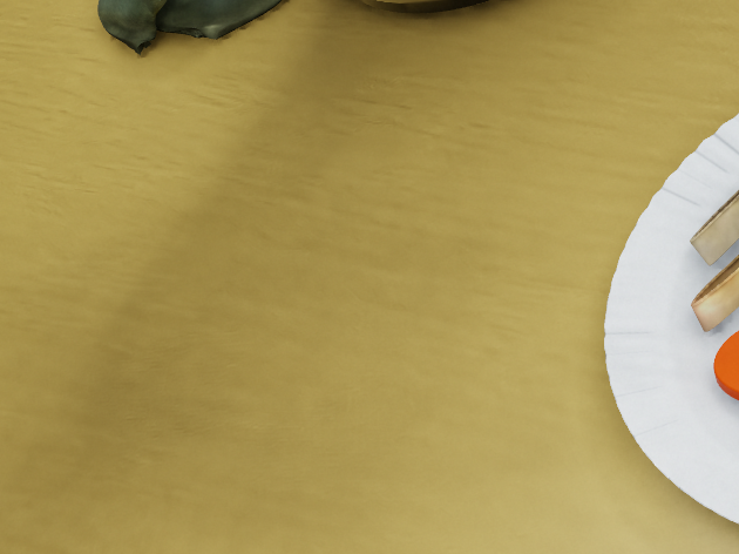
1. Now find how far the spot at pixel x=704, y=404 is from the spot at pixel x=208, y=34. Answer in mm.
341 millimeters
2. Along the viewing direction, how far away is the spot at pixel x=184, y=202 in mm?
Roughly 1031 millimeters from the viewpoint.
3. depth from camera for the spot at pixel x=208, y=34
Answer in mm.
That's 1093 millimeters.
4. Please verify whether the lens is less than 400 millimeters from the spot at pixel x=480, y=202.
No.
